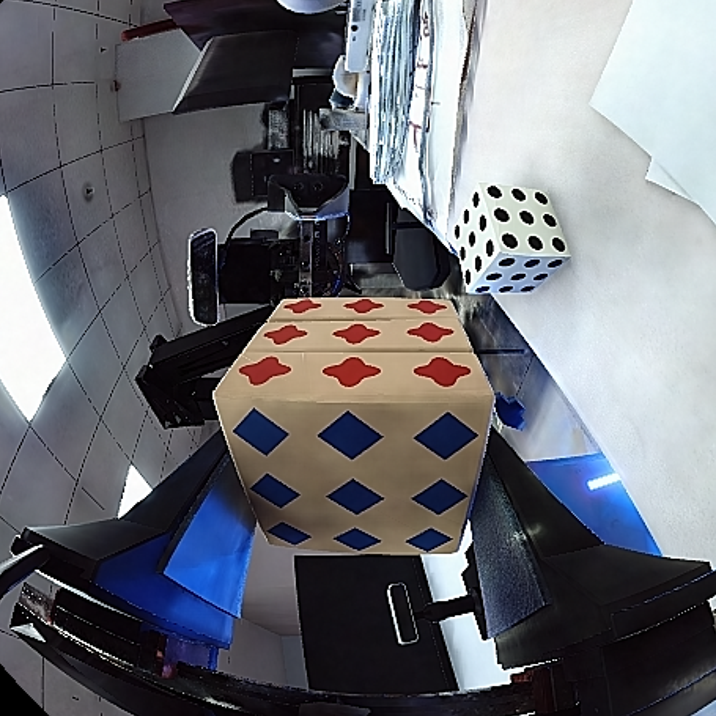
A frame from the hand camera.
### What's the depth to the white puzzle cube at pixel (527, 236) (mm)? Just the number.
195

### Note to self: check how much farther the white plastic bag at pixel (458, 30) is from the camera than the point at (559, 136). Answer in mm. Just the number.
70

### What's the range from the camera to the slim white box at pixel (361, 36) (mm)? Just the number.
404

